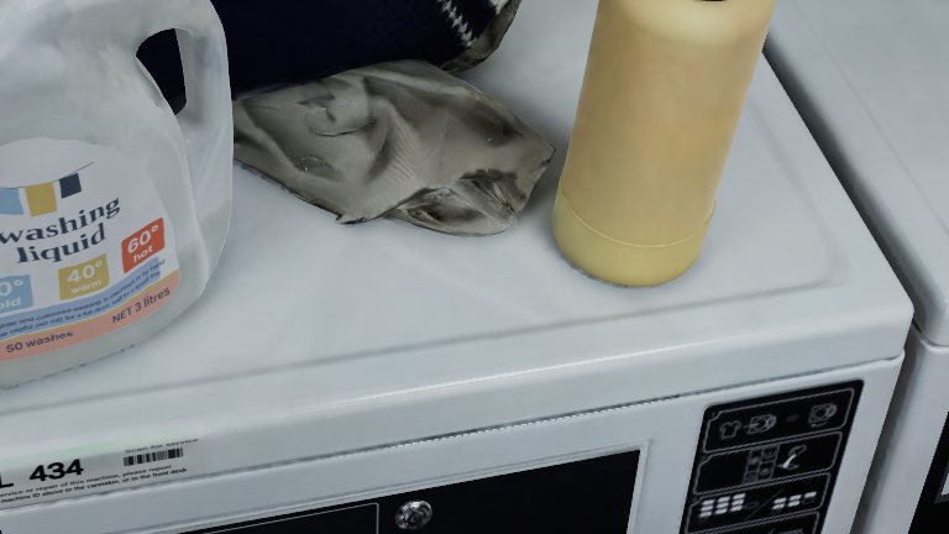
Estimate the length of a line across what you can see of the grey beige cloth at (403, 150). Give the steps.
Actual size: about 10.9 cm
Edges: (372, 64), (433, 231)
Size in pixels = sqrt((433 - 372)^2 + (231 - 64)^2) = 178 px
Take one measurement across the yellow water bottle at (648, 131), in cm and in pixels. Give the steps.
Actual size: about 8.8 cm
Edges: (575, 115), (730, 149)
Size in pixels = sqrt((730 - 575)^2 + (149 - 115)^2) = 159 px
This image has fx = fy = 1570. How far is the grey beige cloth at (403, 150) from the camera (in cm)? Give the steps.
Depth = focal length * actual size / size in pixels = 1570 * 10.9 / 178 = 96.1 cm
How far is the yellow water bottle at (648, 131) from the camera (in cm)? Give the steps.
Depth = focal length * actual size / size in pixels = 1570 * 8.8 / 159 = 86.9 cm
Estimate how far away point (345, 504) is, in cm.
89.7
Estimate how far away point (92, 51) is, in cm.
71.4
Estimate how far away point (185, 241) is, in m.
0.838
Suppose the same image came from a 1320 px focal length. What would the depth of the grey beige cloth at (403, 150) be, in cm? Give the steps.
Depth = focal length * actual size / size in pixels = 1320 * 10.9 / 178 = 80.8 cm
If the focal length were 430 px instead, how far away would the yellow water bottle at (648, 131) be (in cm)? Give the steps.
Depth = focal length * actual size / size in pixels = 430 * 8.8 / 159 = 23.8 cm
